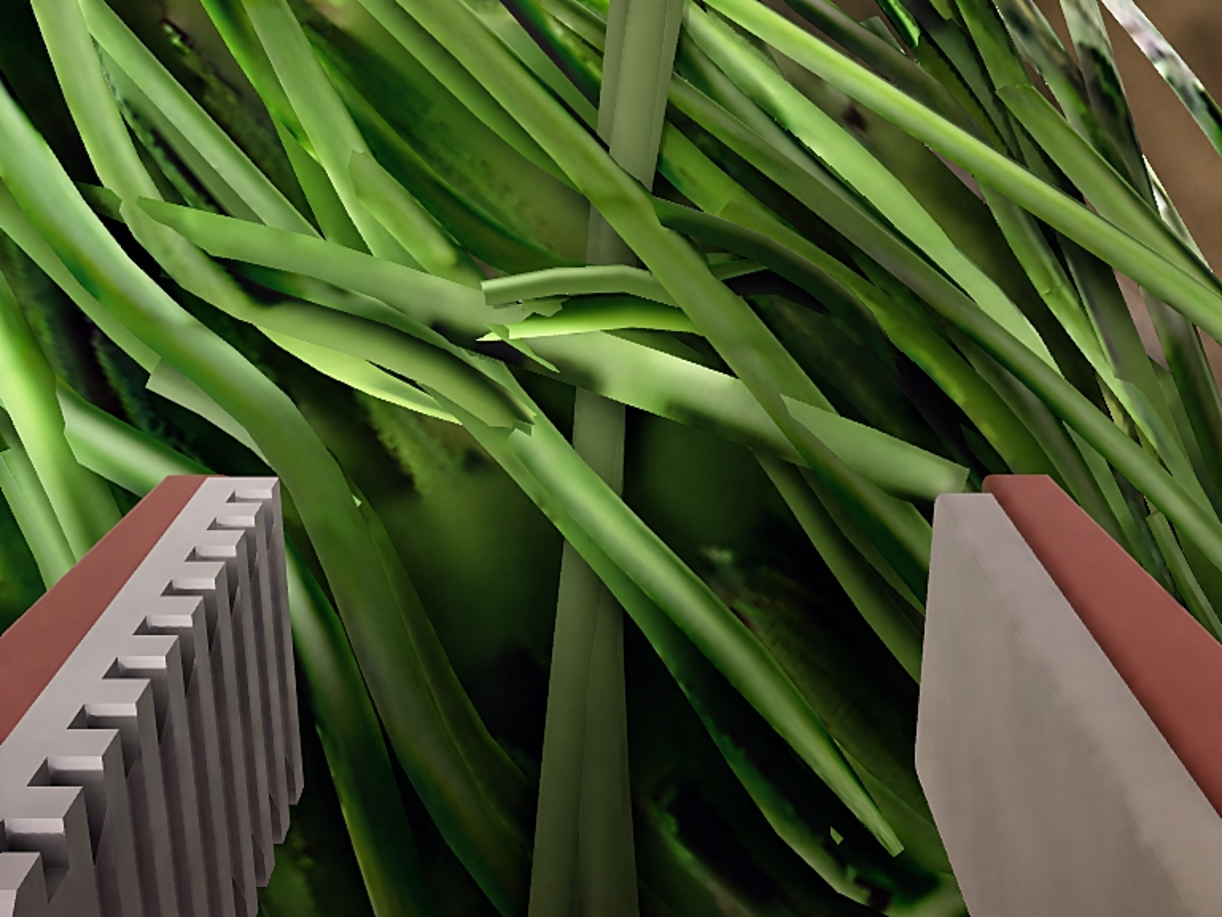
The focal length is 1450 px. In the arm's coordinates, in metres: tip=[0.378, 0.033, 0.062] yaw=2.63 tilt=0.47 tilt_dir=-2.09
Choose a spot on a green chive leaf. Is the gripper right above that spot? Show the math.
Green chive leaf: at (595, 371)
Going straight down, the gripper lands at: (606, 642)
Gap right in the image ≈ -0.001 m
Gap up in the image ≈ 0.026 m
Image right, in the arm's axes = (cos(yaw), sin(yaw)) = (cos(2.63), sin(2.63)) = (-0.872, 0.490)
Image up, in the arm's axes = (-sin(yaw), cos(yaw)) = (-0.490, -0.872)
Move = gap right * image right + gap up * image up = -0.001 * (-0.872, 0.490) + 0.026 * (-0.490, -0.872) = (-0.012, -0.023) m
New position = tip + move = (0.378, 0.033) + (-0.012, -0.023) = (0.366, 0.010) m
Length of the move = sqrt((-0.012)^2 + (-0.023)^2) = 0.026 m
Lined up (within 0.02 m)? 0.026 >= 0.02, so no
